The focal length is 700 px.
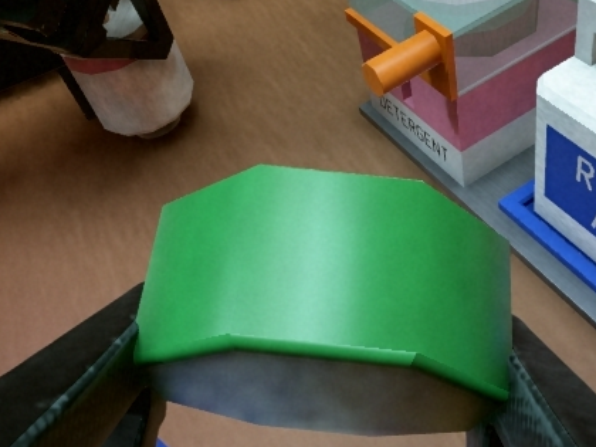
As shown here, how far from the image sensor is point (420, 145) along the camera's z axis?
1.207 feet

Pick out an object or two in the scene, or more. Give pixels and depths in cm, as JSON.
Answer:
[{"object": "green cap", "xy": [378, 339], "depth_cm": 7.2}]

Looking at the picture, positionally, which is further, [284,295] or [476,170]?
[476,170]

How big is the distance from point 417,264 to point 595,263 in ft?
0.826

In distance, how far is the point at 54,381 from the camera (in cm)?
7.2

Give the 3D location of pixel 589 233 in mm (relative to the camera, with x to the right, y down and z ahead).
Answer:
(123, 4, 290)

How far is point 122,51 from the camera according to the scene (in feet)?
1.155

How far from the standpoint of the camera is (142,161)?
16.84 inches

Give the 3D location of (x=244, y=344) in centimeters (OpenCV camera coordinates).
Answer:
(-0.5, 1.2, 7.3)

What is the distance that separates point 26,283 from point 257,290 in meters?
0.342

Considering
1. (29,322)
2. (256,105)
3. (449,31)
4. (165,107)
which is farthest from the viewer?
(256,105)

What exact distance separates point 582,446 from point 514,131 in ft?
0.963

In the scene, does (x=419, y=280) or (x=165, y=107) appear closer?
(x=419, y=280)

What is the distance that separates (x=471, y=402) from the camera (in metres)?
0.082

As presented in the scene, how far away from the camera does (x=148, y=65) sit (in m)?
0.388

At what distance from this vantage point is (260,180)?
80 millimetres

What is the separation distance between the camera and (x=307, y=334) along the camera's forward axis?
0.072 m

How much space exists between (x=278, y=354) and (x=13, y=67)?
1.569ft
